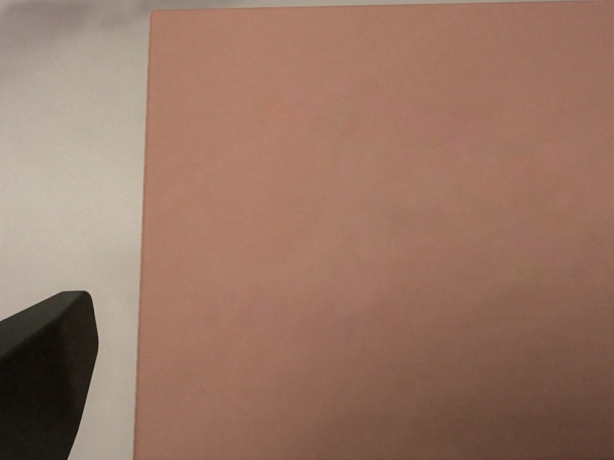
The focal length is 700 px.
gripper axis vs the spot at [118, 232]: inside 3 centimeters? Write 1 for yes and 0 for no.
0
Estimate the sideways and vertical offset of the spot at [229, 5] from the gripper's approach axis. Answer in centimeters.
Left 3.1 centimeters, then up 3.7 centimeters
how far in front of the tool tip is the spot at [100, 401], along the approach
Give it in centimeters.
About 5.0 centimeters
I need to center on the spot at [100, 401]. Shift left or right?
Left
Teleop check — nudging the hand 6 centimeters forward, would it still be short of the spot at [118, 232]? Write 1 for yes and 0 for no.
1
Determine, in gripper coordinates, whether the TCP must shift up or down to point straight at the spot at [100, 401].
Down
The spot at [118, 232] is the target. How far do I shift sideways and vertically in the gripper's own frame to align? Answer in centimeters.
Left 6.0 centimeters, then down 1.8 centimeters
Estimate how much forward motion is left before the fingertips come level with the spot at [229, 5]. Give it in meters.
About 0.123 meters
